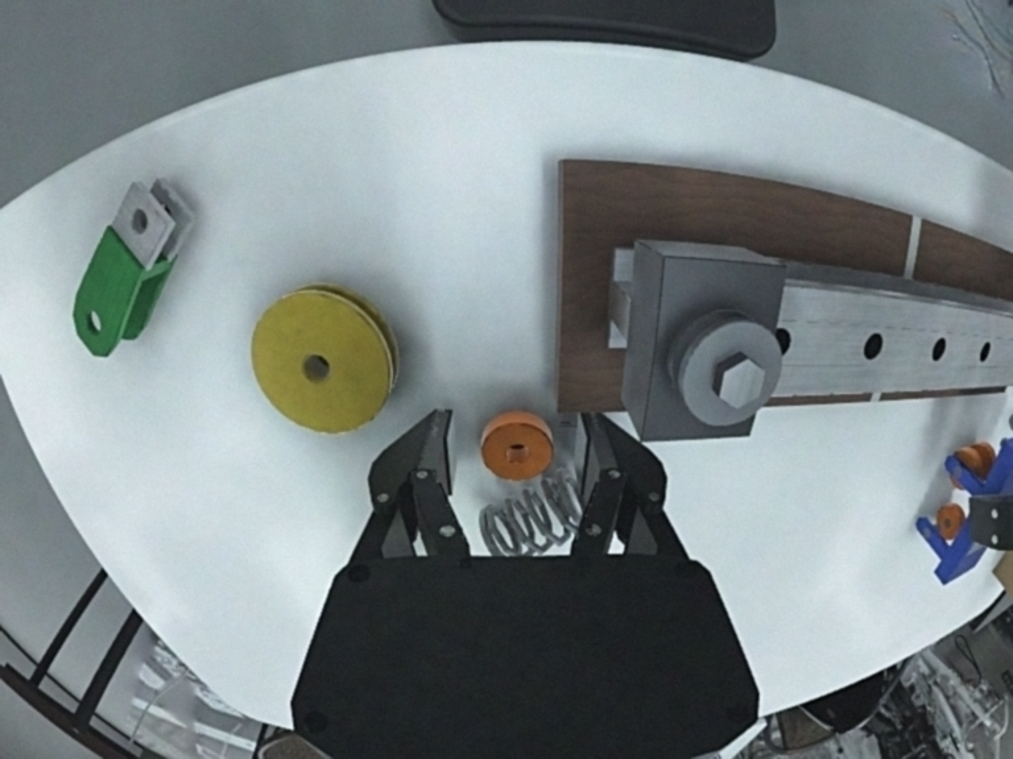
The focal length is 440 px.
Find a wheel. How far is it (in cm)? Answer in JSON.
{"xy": [517, 465], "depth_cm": 17.1}
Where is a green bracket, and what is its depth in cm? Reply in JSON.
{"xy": [107, 287], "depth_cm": 12.1}
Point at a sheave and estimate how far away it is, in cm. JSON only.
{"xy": [301, 316], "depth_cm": 13.9}
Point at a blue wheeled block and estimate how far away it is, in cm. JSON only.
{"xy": [954, 517], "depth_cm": 19.4}
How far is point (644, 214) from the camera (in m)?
0.122
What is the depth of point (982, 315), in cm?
9.2
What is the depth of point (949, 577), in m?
0.171
